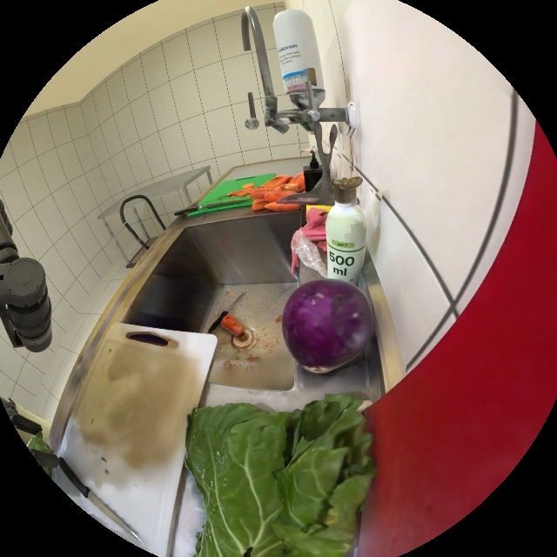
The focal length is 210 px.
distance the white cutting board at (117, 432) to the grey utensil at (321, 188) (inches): 20
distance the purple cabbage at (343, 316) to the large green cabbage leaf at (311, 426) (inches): 5
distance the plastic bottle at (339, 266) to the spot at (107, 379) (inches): 18
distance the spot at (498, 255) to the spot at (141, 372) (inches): 16
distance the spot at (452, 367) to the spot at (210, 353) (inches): 12
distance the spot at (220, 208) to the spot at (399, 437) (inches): 31
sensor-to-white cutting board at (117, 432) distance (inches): 7
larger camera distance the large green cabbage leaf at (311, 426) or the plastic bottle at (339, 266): plastic bottle
